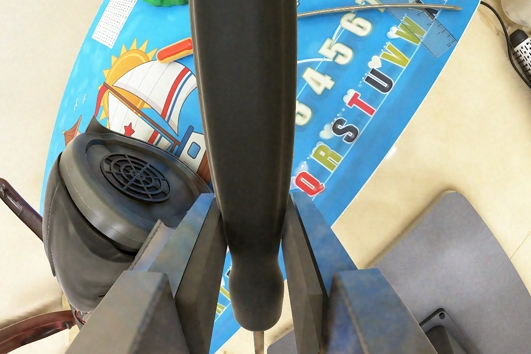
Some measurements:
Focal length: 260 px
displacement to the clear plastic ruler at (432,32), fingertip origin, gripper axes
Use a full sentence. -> The move is 12.2 cm to the right, 9.5 cm up and 9.4 cm forward.
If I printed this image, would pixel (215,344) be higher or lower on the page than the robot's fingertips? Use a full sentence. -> In the image, pixel (215,344) appears lower than the robot's fingertips.
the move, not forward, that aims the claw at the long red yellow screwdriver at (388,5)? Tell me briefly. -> That's 9.3 cm to the right and 11.2 cm up.
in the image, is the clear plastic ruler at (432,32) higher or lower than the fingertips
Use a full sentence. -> In the image, the clear plastic ruler at (432,32) appears higher than the fingertips.
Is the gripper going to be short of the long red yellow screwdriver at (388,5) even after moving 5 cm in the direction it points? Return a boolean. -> True
